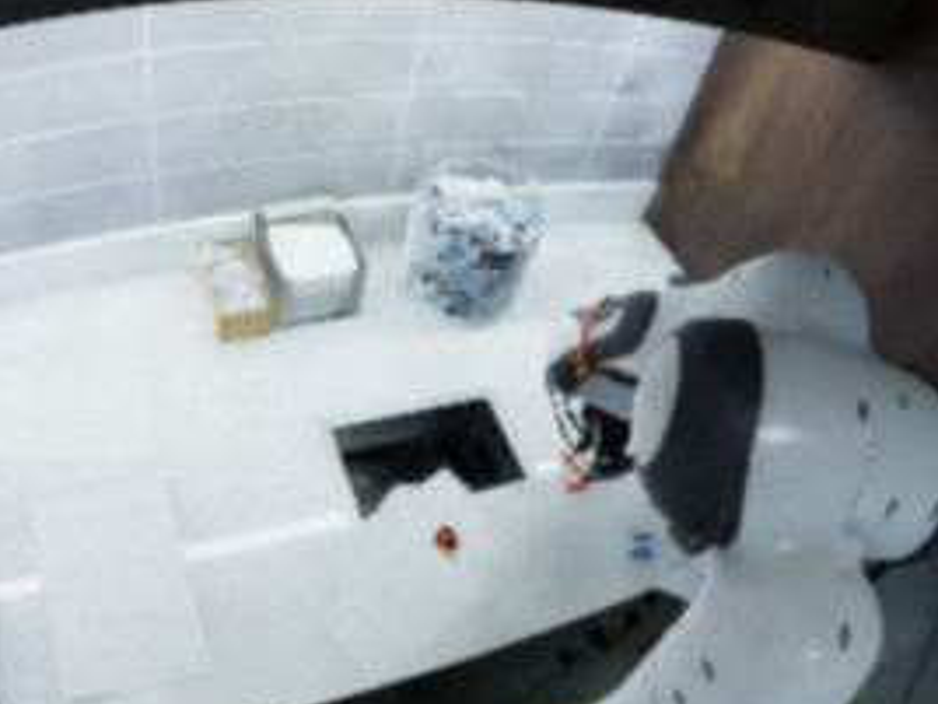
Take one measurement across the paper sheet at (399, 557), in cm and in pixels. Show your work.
Real size: about 17.8 cm
Edge pixels: (367, 518), (453, 623)
Apparent size = sqrt((453 - 367)^2 + (623 - 518)^2) = 136 px
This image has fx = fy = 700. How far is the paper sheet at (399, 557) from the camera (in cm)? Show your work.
Distance = focal length * real size / apparent size = 700 * 17.8 / 136 = 91.6 cm
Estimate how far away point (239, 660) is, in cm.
78.5
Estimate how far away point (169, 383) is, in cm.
100.9
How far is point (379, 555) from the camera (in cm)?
89.1
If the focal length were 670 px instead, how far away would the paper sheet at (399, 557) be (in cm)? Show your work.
Distance = focal length * real size / apparent size = 670 * 17.8 / 136 = 87.7 cm
